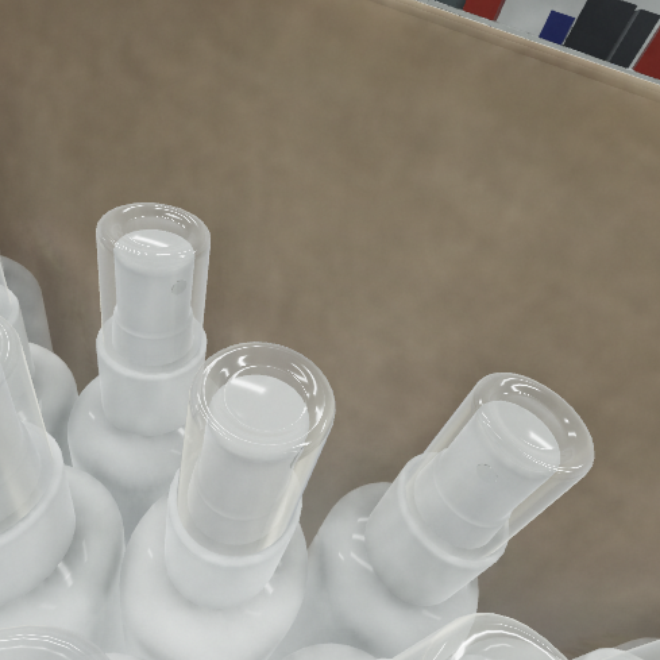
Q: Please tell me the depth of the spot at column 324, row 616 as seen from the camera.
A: 9.9 cm
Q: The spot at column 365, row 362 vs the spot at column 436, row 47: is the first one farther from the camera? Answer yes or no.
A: yes
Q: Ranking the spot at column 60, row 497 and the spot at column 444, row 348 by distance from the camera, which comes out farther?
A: the spot at column 444, row 348
